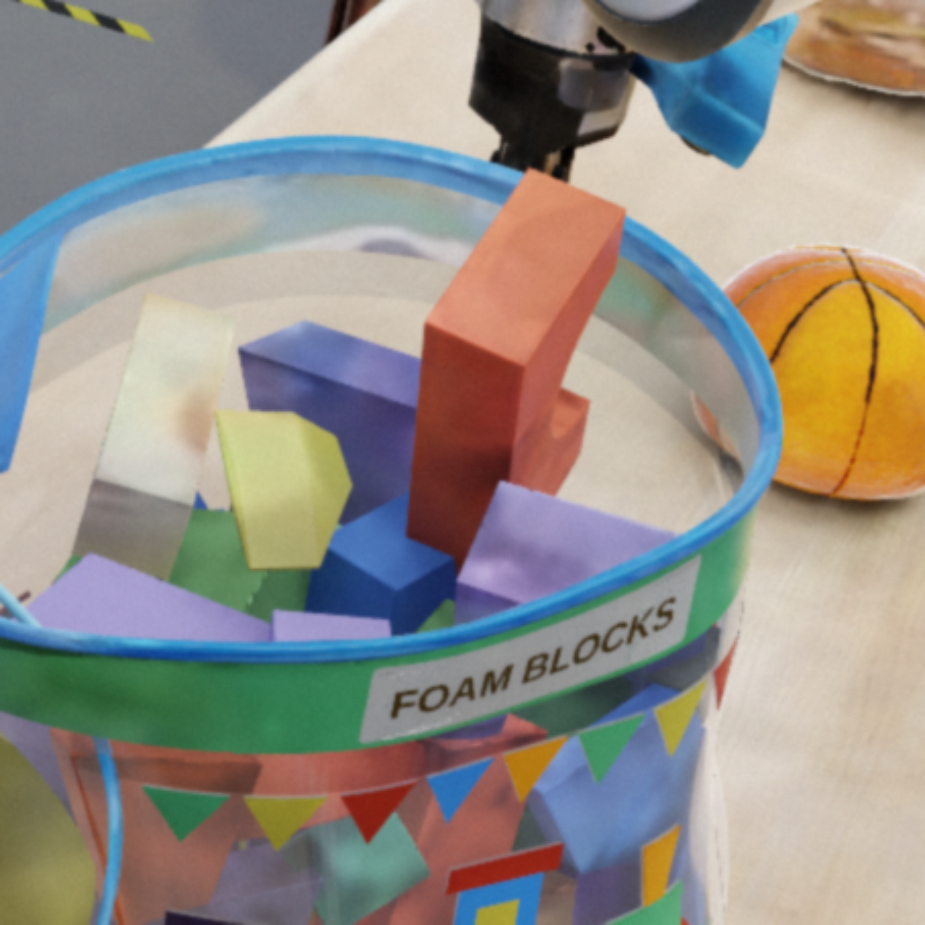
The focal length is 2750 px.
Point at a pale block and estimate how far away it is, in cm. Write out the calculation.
Pixel: (131, 496)
Opposite edges: (108, 422), (205, 450)
Size in the image = √((205 − 108)² + (450 − 422)²) = 101 px
Actual size ≈ 3.4 cm
Distance from the camera = focal length × actual size / size in the image = 2750 × 3.4 / 101 = 92.6 cm
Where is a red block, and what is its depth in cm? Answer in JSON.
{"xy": [557, 231], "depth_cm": 90.1}
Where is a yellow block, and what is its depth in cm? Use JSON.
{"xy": [282, 477], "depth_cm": 91.1}
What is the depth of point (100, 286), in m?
0.985
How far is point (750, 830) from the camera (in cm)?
114.5
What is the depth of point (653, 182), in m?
1.600
